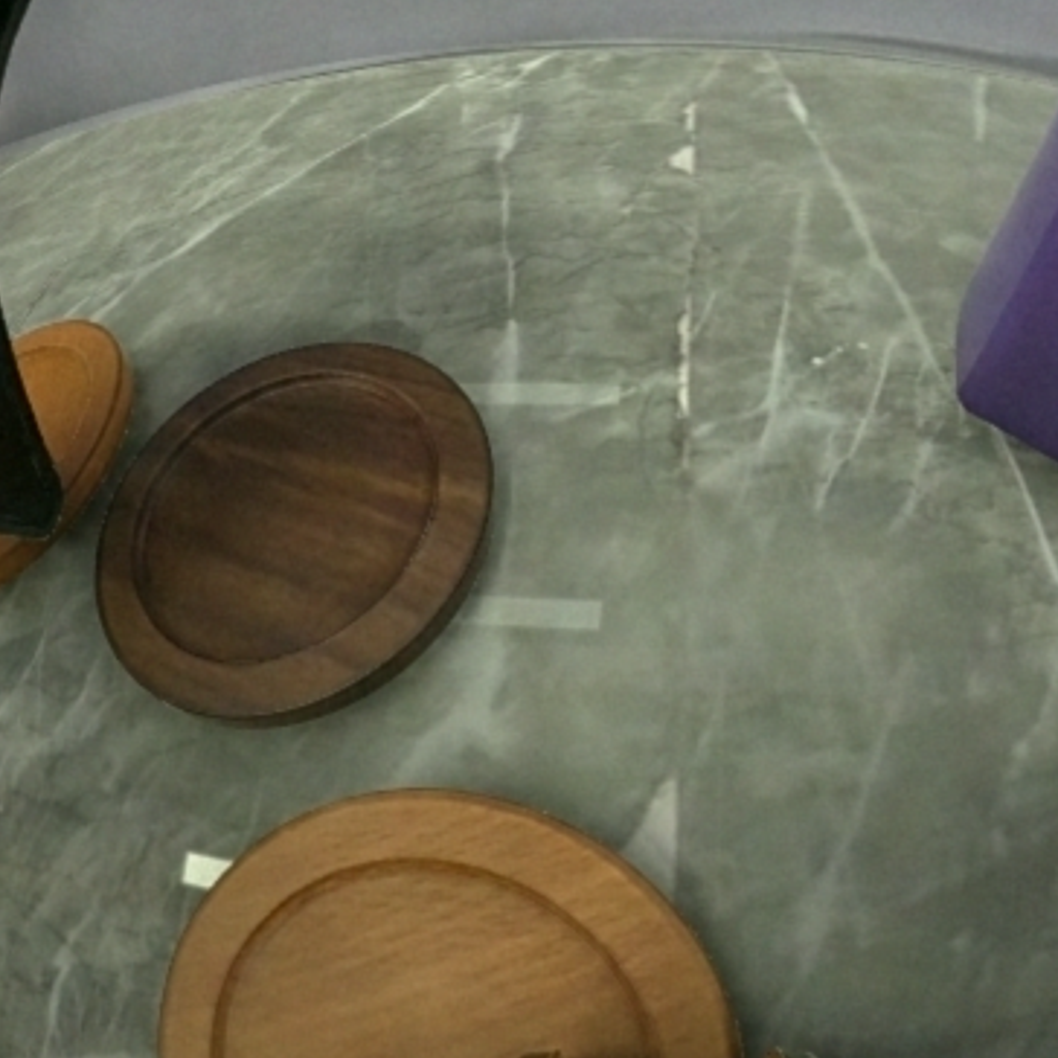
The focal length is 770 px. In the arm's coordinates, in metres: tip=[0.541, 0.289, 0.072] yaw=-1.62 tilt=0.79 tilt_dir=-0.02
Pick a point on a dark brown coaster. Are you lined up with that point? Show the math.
Dark brown coaster: pixel (324, 553)
Going straight down, the gripper lands at: (667, 1037)
Gap right in the picture ≈ -0.064 m
Gap up in the picture ≈ 0.081 m
Picture right, in the arm's axes = (cos(yaw), sin(yaw)) = (cos(-1.62), sin(-1.62)) = (-0.049, -0.999)
Picture up, in the arm's axes = (-sin(yaw), cos(yaw)) = (0.999, -0.049)
Move = gap right × picture right + gap up × picture up = -0.064 × (-0.049, -0.999) + 0.081 × (0.999, -0.049) = (0.084, 0.060) m
Target = tip + move = (0.541, 0.289) + (0.084, 0.060) = (0.625, 0.349) m
Distance to move = √(0.084² + 0.060²) = 0.103 m
Lined up (within 0.02 m)? 0.103 ≥ 0.02, so no
